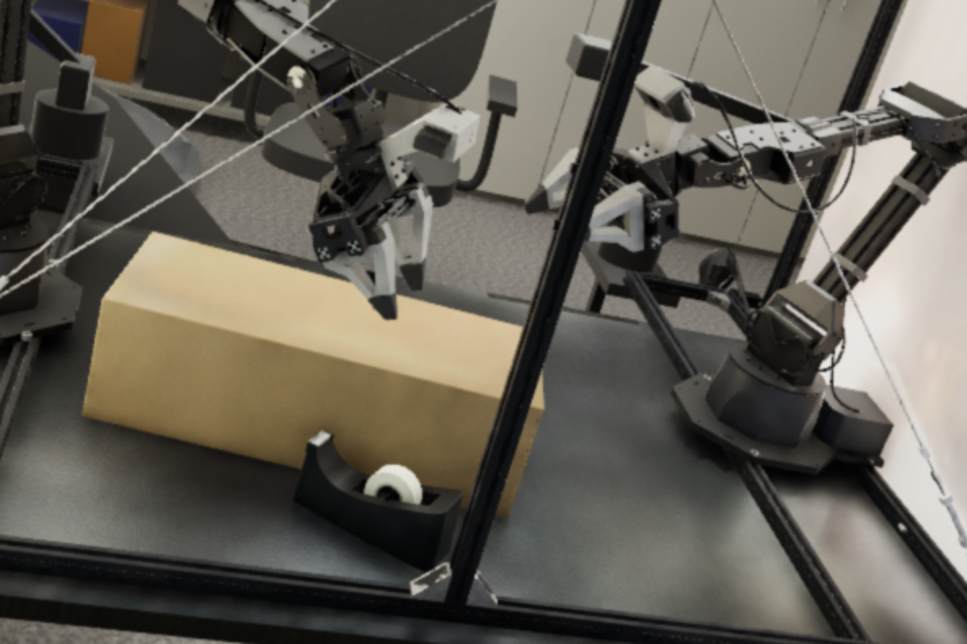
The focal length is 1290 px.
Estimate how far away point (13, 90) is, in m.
1.277
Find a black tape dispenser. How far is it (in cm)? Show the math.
Location: (372, 519)
Edge pixels: (301, 468), (453, 535)
Size in pixels = √((453 - 301)² + (535 - 468)²) = 166 px
Actual size ≈ 15.3 cm
Depth = focal length × actual size / size in pixels = 1290 × 15.3 / 166 = 118.9 cm
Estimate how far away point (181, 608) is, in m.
1.031
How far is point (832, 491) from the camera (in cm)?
154.2
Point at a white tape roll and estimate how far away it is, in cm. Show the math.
Location: (384, 481)
Edge pixels: (368, 479), (420, 486)
Size in pixels = √((420 - 368)² + (486 - 479)²) = 52 px
Actual size ≈ 4.8 cm
Depth = focal length × actual size / size in pixels = 1290 × 4.8 / 52 = 119.1 cm
